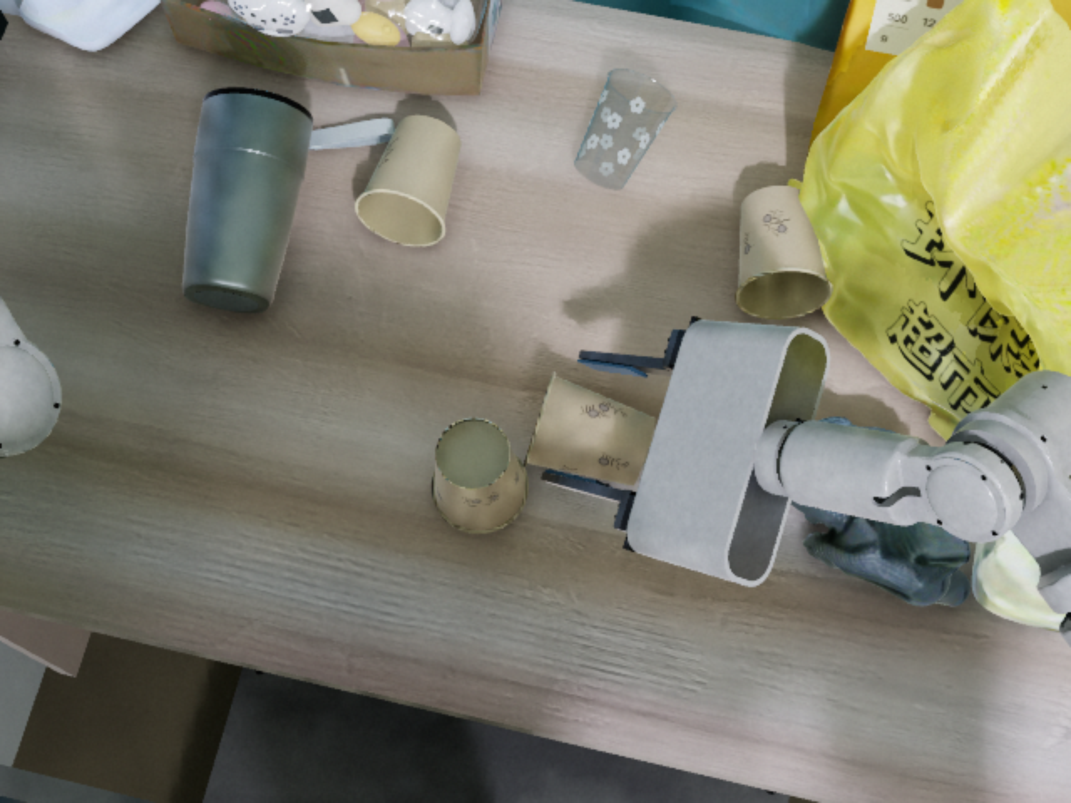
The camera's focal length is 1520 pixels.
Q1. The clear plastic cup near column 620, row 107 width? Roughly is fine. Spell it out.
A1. Five centimetres.

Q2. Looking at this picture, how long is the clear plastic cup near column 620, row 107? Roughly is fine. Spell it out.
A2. Nine centimetres.

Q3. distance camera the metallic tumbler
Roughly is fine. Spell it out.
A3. One hundred fourteen centimetres.

